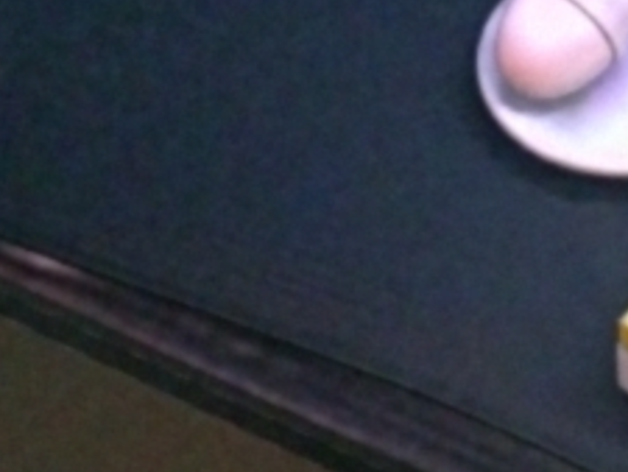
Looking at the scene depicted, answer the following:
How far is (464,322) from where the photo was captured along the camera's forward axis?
0.99 m

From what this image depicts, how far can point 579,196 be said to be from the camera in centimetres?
102.1

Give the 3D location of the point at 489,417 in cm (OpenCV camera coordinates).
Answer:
(5.4, 5.6, 96.9)

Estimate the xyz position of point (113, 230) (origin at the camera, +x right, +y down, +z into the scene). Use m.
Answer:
(-0.065, -0.002, 1.030)

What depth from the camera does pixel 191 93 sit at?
1064 millimetres

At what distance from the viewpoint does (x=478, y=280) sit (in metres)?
1.00

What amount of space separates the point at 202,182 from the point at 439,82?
0.287 ft

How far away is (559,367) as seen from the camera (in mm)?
980

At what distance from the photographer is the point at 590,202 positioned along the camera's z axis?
40.13 inches

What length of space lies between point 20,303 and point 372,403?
0.13 meters

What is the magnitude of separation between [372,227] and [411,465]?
9.3 cm

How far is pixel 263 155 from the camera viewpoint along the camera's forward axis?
1.04 m

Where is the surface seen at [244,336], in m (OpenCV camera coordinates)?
(-0.022, 0.032, 1.000)

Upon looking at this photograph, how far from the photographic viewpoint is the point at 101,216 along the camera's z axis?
1.03 metres

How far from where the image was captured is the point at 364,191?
1.03m
